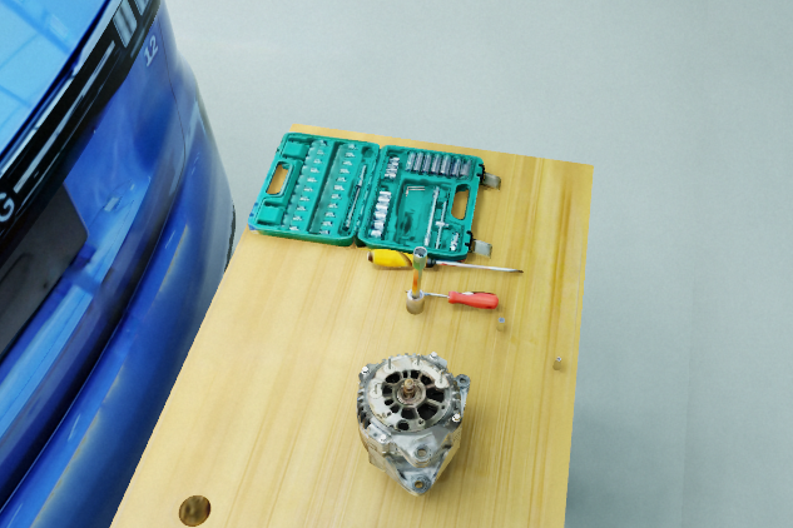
Prompt: I'm curious how wide the silver alternator at <406, 401> is. Report lengths in feet. Format: JSON
Response: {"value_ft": 0.5}

Prompt: The silver alternator at <406, 401> — depth (feet)? Format: JSON
Response: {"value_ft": 3.3}

